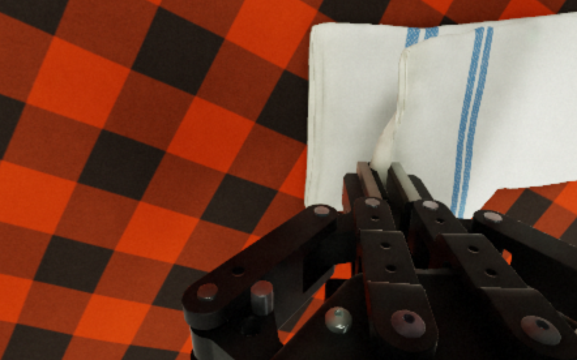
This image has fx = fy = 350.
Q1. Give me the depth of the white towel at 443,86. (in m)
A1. 0.170 m

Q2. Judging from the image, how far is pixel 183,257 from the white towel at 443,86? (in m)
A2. 0.209 m

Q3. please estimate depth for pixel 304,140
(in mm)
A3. 245 mm

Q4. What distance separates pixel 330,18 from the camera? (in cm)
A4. 21.4 cm

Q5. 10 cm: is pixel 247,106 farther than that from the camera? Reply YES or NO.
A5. YES

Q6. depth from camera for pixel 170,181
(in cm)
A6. 23.8 cm

